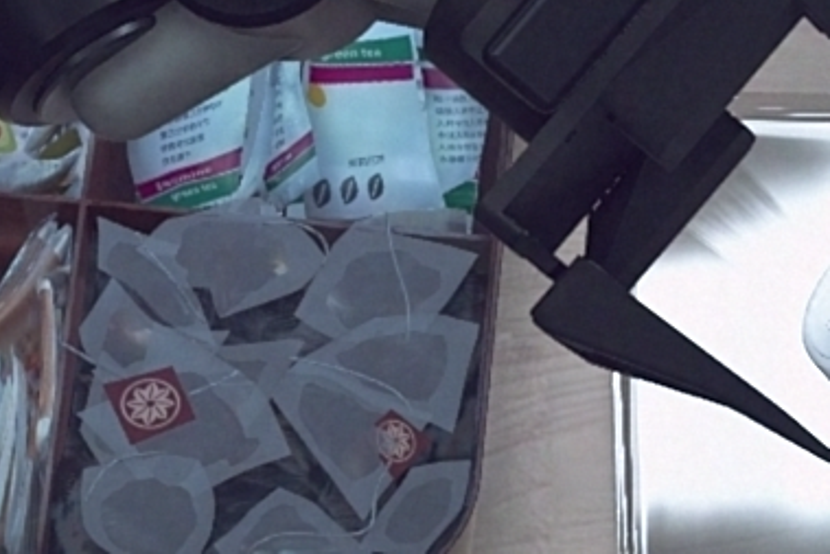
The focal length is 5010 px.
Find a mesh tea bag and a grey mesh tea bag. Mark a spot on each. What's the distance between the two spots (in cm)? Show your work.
Mesh tea bag: at (369, 434), depth ≈ 147.9 cm
Grey mesh tea bag: at (423, 375), depth ≈ 148.8 cm
Difference across the image ≈ 2.4 cm
Depth difference = 148.8 - 147.9 = 0.9 cm
Distance = sqrt(difference across the image^2 + depth difference^2) = sqrt(2.4^2 + 0.9^2) = 2.6 cm
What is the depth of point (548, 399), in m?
1.55
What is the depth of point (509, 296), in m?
1.56
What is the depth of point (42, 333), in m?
1.50
